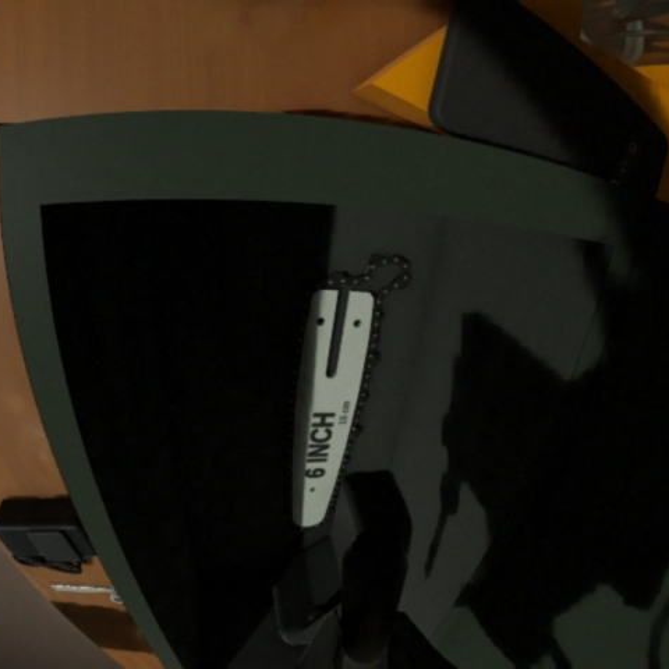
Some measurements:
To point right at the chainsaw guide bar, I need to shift 15mm to the left and 49mm up.
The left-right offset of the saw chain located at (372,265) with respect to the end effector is 9mm to the right.
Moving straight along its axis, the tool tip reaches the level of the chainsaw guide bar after 132mm.
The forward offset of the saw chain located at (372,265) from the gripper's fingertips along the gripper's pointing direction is 109mm.
